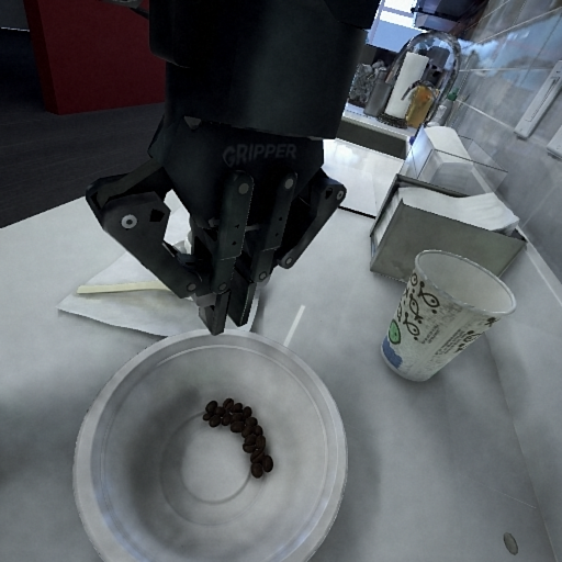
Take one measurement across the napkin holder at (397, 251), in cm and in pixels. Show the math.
True size ≈ 22.0 cm
Endpoints: (375, 220), (512, 262)
Size in the image = √((512 − 375)² + (262 − 220)²) = 143 px
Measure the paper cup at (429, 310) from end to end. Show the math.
True size ≈ 12.9 cm
Endpoints: (380, 349), (485, 268)
Size in the image = √((485 − 380)² + (349 − 268)²) = 133 px
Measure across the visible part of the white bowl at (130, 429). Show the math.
True size ≈ 15.2 cm
Endpoints: (76, 445), (346, 445)
Size in the image = 346 − 76 = 270 px
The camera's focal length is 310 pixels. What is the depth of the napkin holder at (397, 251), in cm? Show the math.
Distance = focal length × true size / size in the image = 310 × 22.0 / 143 = 47.7 cm
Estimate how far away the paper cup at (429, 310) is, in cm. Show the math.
Distance = focal length × true size / size in the image = 310 × 12.9 / 133 = 30.1 cm
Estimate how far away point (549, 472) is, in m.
0.253
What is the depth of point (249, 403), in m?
0.258
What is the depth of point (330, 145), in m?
1.046
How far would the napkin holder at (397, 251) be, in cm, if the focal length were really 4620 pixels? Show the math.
Distance = focal length × true size / size in the image = 4620 × 22.0 / 143 = 710.8 cm
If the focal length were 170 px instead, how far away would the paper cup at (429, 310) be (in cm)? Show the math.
Distance = focal length × true size / size in the image = 170 × 12.9 / 133 = 16.5 cm
